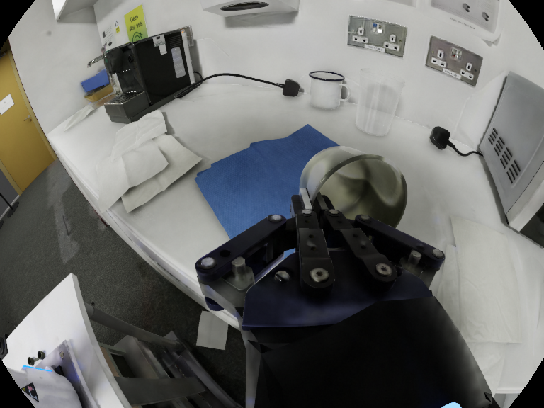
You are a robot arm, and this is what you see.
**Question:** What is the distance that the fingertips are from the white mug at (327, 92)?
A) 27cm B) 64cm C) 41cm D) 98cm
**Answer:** C) 41cm

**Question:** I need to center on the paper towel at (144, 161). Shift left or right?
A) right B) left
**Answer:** B) left

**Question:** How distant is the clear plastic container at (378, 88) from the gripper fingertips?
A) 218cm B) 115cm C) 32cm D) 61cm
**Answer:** C) 32cm

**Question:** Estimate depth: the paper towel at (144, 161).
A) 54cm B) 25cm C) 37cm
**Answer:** C) 37cm

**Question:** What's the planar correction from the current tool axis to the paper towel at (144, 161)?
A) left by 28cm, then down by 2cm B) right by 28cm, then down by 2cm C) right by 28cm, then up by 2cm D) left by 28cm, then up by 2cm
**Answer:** A) left by 28cm, then down by 2cm

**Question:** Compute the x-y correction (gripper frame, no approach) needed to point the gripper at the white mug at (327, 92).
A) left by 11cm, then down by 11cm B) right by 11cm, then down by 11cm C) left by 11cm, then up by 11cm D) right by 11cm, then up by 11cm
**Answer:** D) right by 11cm, then up by 11cm

